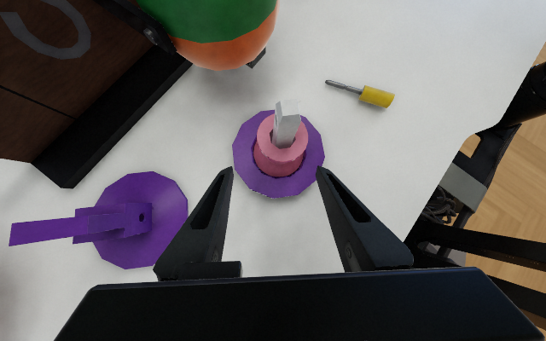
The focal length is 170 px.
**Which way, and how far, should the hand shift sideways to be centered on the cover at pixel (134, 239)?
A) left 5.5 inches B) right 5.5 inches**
A) left 5.5 inches

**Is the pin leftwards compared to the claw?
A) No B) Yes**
A) No

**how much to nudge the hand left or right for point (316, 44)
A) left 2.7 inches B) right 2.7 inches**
B) right 2.7 inches

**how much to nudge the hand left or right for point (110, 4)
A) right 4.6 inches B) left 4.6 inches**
B) left 4.6 inches

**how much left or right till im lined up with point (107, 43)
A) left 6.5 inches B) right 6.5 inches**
A) left 6.5 inches

